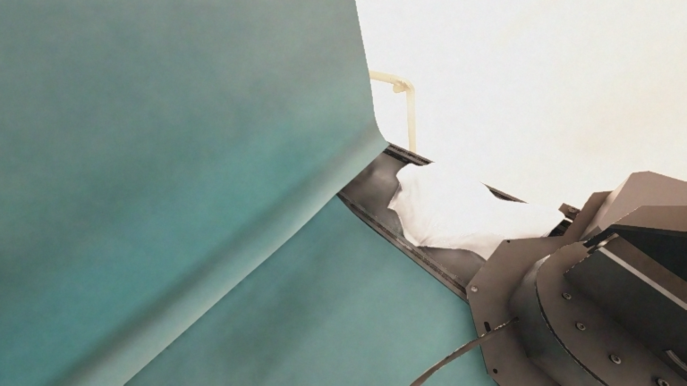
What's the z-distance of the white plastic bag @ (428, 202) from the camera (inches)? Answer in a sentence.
I'd say 14.0 in.

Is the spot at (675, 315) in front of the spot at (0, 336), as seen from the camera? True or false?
true

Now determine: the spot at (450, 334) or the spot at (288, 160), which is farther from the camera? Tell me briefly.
Probably the spot at (288, 160).

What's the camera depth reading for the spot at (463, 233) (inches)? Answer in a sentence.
It's roughly 13.6 in from the lens.

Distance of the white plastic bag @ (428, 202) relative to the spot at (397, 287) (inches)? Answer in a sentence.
That's roughly 5.4 in.

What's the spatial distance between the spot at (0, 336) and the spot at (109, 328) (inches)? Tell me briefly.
Just about 3.6 in.

